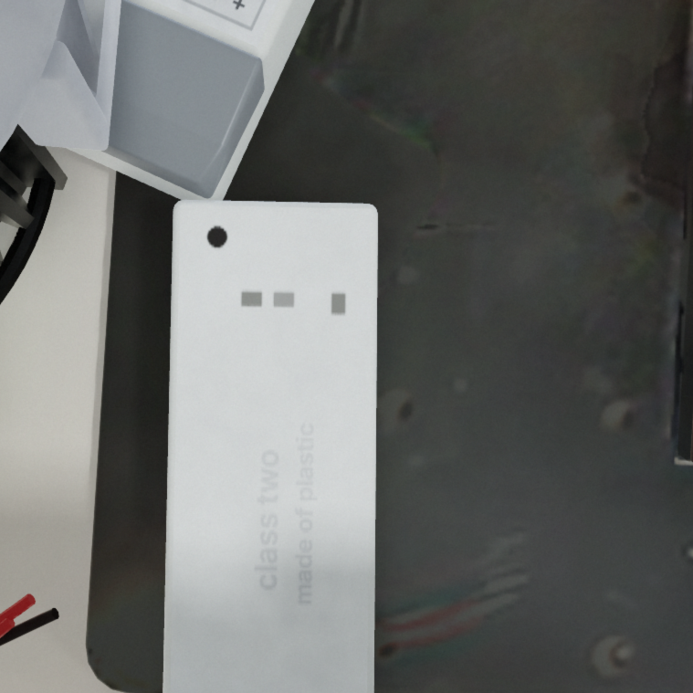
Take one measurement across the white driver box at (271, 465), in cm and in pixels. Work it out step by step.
Real size ≈ 3.0 cm
Edge pixels: (168, 465), (375, 466)
Size in the image = √((375 - 168)² + (466 - 465)²) = 207 px
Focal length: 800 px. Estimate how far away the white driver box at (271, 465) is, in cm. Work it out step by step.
Distance from the camera = focal length × real size / size in the image = 800 × 3.0 / 207 = 11.6 cm
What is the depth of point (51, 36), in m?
0.08
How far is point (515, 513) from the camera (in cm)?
13.7
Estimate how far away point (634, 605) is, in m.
0.14
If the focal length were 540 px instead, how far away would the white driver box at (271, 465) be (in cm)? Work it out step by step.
Distance from the camera = focal length × real size / size in the image = 540 × 3.0 / 207 = 7.8 cm
